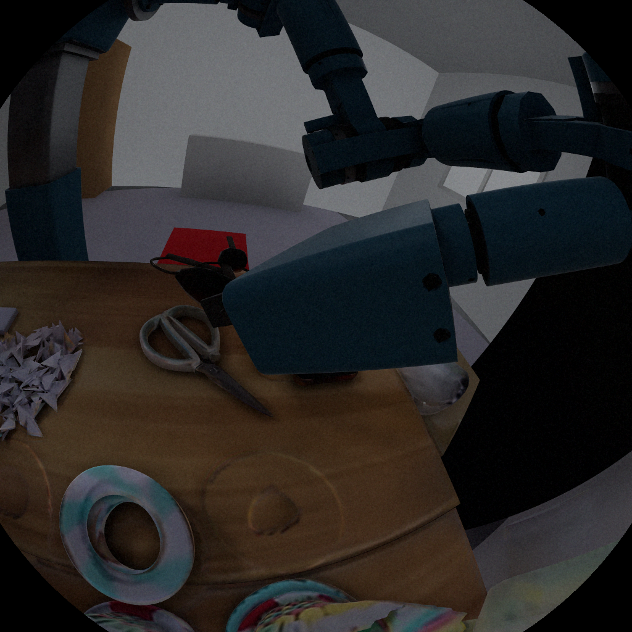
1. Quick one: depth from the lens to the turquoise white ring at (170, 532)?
10.1 cm
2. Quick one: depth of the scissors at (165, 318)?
25.6 cm
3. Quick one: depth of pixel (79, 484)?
9.5 cm
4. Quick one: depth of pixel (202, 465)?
17.2 cm
